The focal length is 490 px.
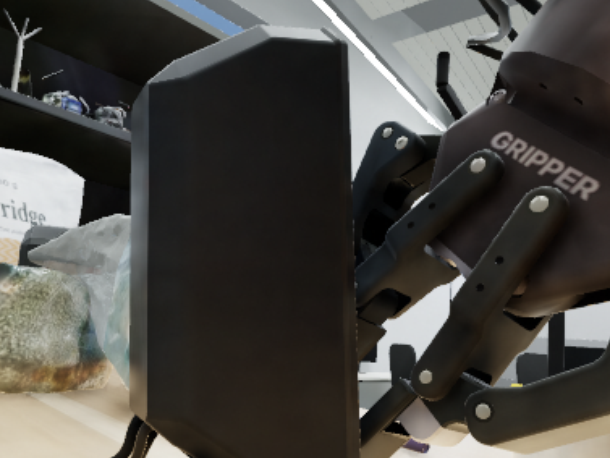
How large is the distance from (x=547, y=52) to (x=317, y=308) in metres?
0.089

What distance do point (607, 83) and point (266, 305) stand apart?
3.89 inches

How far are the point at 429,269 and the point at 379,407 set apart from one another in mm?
51

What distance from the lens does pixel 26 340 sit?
40.6 centimetres

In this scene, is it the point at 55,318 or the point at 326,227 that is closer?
the point at 326,227

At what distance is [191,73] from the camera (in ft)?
0.452

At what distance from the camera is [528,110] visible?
15.5 cm

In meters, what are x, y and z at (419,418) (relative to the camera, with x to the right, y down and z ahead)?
(0.034, 0.056, 0.141)

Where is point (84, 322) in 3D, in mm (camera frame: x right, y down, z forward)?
(-215, 93, 463)

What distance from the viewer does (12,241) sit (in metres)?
0.599

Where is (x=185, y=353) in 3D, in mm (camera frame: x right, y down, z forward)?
(-32, 33, 125)

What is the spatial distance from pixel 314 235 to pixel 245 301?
0.092 feet

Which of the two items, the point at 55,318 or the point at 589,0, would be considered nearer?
the point at 589,0

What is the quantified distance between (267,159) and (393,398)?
3.20 inches

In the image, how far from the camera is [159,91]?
139mm

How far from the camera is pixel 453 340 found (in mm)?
139

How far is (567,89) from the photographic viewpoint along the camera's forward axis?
0.128 m

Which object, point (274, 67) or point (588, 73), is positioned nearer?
point (588, 73)

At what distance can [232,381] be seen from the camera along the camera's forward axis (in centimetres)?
12.8

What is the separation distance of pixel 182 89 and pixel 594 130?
11.2cm

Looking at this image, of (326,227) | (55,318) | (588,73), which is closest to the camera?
(588,73)

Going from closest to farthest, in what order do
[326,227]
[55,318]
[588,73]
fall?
1. [588,73]
2. [326,227]
3. [55,318]

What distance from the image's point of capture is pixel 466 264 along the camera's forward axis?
0.491 ft
